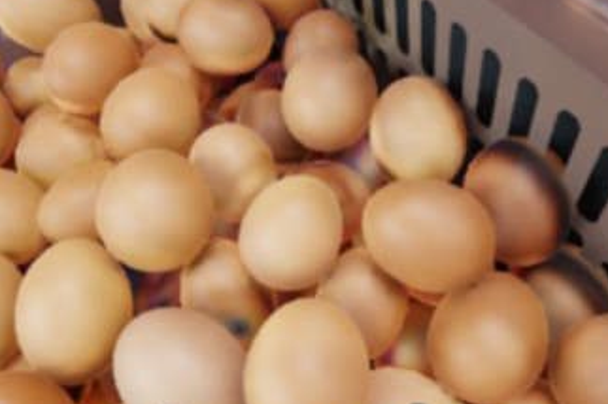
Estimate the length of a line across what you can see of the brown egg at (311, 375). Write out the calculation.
Actual span ≈ 3.9 cm
Opposite edges: (243, 375), (370, 375)
Apparent span = 370 - 243 = 127 px
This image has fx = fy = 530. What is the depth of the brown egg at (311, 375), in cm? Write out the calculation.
Distance from the camera = focal length * actual span / apparent span = 530 * 3.9 / 127 = 16.3 cm
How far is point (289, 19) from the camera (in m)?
0.28
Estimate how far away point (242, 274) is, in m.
0.20
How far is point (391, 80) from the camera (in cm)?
27.6
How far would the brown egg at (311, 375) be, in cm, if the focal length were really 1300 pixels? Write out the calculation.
Distance from the camera = focal length * actual span / apparent span = 1300 * 3.9 / 127 = 39.9 cm
